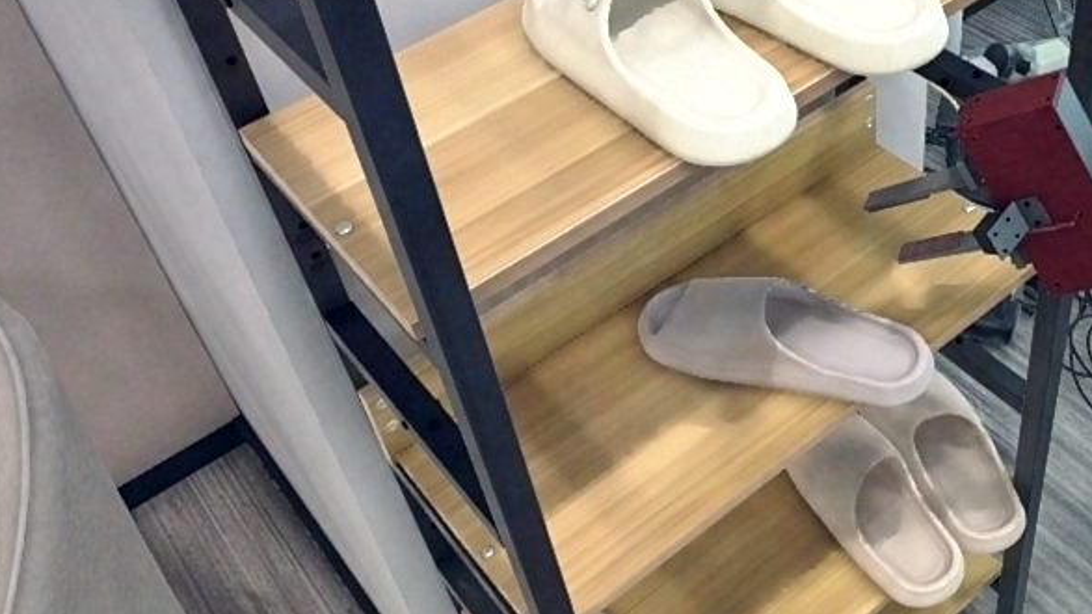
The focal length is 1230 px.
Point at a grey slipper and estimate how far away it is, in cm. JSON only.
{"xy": [841, 345], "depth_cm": 108.0}
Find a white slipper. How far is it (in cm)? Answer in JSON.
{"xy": [732, 103], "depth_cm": 74.9}
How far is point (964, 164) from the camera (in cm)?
88.1
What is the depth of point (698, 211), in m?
1.169
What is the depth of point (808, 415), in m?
1.052
